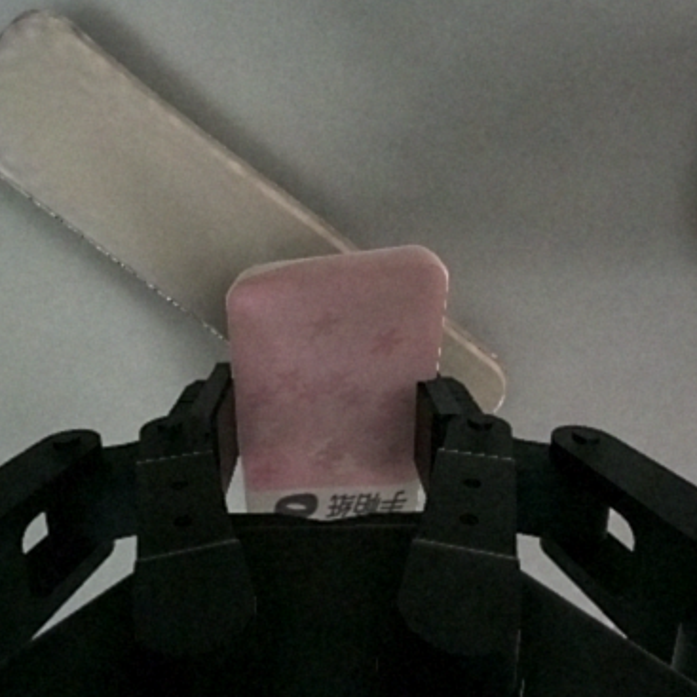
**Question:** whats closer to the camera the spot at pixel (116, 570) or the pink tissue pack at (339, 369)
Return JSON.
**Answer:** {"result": "pink tissue pack at (339, 369)"}

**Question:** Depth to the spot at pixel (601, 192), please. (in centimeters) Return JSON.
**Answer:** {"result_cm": 20}

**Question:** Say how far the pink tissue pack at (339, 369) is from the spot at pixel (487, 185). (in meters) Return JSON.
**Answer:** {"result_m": 0.10}

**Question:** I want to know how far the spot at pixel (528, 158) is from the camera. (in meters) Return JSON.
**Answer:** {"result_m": 0.19}

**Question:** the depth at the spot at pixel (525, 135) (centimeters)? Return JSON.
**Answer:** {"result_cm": 19}

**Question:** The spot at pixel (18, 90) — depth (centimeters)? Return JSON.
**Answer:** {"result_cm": 15}

